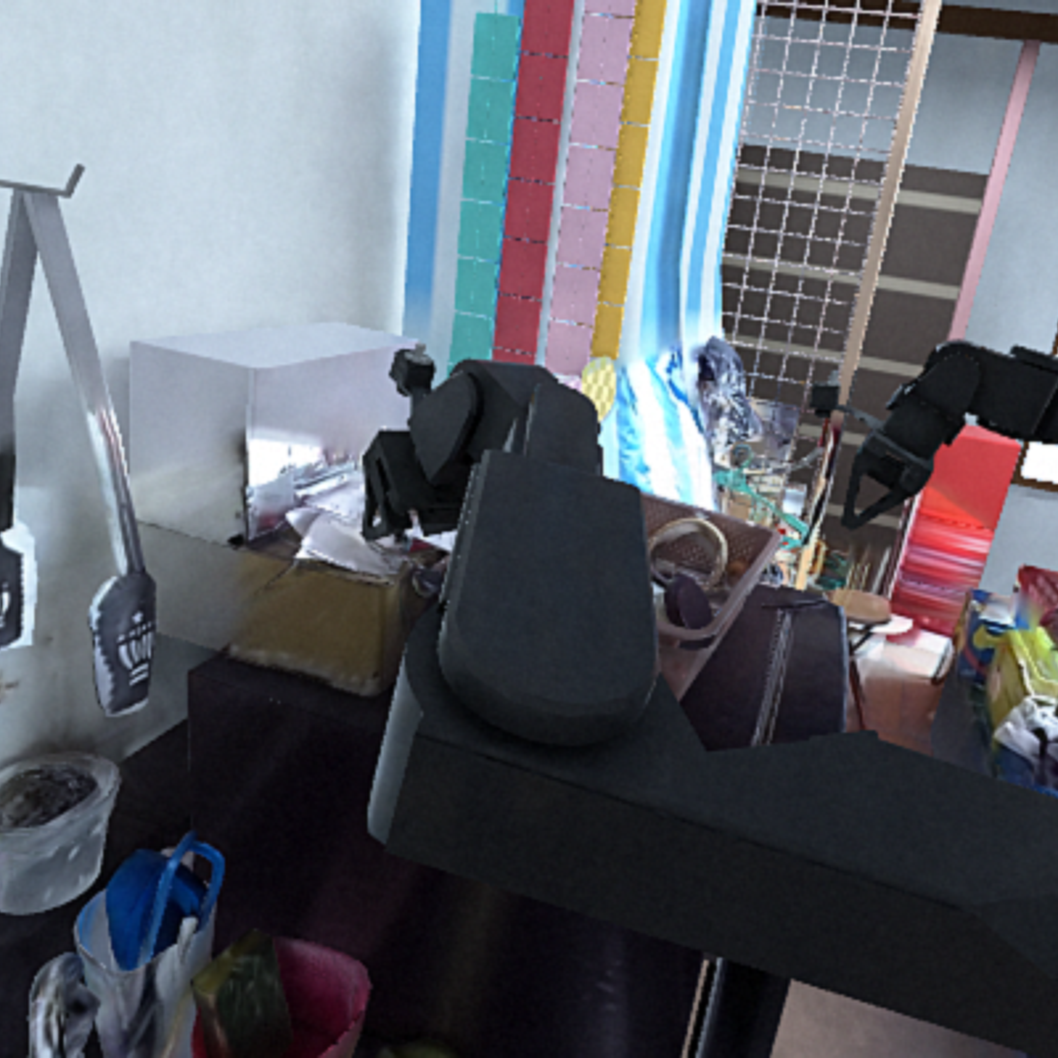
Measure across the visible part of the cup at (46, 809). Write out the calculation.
Physical size ≈ 11.4 cm
Endpoints: (37, 756), (64, 901)
Size in pixels = sqrt((64 - 37)^2 + (901 - 756)^2) = 147 px
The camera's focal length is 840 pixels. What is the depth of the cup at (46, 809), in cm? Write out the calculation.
Distance = focal length * physical size / size in pixels = 840 * 11.4 / 147 = 65.1 cm
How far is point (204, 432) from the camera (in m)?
0.657
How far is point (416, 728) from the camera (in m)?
0.282
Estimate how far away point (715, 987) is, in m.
0.622
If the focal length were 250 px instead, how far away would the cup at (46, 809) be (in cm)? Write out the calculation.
Distance = focal length * physical size / size in pixels = 250 * 11.4 / 147 = 19.4 cm
